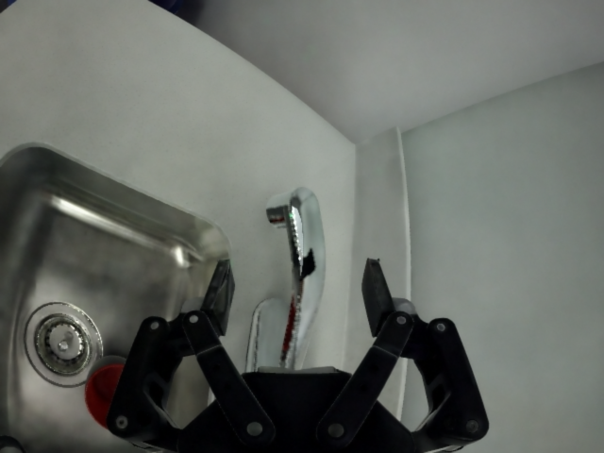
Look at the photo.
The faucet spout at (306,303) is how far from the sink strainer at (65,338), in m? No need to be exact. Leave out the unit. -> 0.36
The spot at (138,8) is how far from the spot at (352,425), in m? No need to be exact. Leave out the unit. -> 0.46
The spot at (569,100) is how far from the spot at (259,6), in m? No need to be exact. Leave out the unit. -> 0.67
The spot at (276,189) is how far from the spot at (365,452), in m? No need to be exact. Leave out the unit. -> 0.31
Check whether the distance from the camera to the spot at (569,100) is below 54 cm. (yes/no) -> Yes.
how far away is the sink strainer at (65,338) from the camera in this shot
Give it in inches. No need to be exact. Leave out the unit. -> 10
